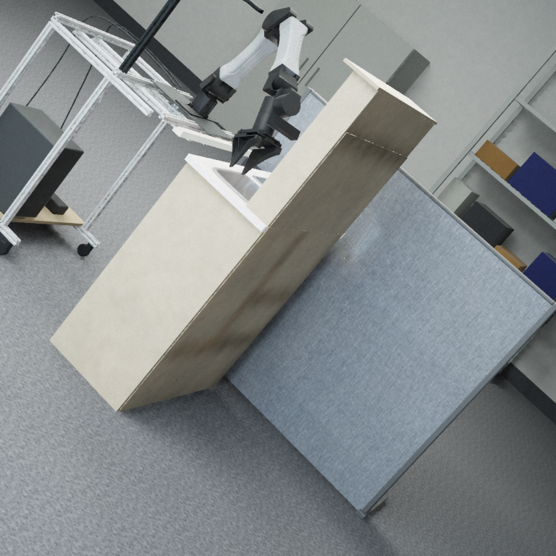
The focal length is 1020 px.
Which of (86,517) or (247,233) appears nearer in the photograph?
(86,517)

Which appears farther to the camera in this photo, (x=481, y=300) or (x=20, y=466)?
(x=481, y=300)

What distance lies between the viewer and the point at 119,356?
266.9cm

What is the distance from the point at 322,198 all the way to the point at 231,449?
2.627 ft

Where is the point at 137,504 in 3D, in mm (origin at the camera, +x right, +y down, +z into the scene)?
(-328, 527, 2382)

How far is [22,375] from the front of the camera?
250.4 cm

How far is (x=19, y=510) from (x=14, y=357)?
0.57 metres

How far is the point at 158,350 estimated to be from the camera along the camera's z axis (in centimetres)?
262.8

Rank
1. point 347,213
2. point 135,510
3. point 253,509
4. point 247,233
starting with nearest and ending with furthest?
1. point 135,510
2. point 247,233
3. point 253,509
4. point 347,213

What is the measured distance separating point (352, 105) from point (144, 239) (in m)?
0.64

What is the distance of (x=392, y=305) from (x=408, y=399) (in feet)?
0.96

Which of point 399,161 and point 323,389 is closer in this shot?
point 399,161

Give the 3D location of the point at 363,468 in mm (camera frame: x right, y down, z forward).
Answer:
(266, 593, 3194)

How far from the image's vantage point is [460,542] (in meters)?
3.60

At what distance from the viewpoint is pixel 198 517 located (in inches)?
99.21

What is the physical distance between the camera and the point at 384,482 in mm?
3170

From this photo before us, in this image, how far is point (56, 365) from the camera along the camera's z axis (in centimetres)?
265.9

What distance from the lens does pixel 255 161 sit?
8.800 ft

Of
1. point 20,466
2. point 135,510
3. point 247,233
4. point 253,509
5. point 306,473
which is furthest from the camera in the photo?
point 306,473

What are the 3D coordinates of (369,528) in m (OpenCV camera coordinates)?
(0.284, 0.775, 3.169)

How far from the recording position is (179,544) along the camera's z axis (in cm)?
236.7

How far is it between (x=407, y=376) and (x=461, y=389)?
0.553 ft

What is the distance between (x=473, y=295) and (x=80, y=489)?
1361 millimetres
